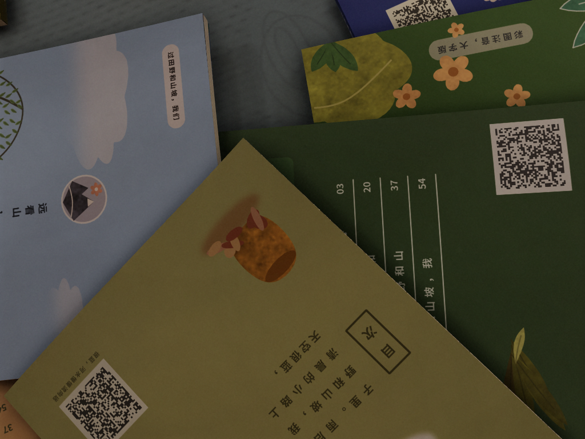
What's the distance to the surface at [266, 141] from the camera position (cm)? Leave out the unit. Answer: 23.4
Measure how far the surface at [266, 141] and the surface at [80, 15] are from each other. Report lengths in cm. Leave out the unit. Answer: 14.0
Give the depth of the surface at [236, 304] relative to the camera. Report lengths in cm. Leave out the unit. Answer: 21.1
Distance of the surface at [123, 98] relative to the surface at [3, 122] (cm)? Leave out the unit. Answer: 6.9
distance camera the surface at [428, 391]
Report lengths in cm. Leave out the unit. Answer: 19.9
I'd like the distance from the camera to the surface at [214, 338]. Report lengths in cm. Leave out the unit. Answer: 21.1
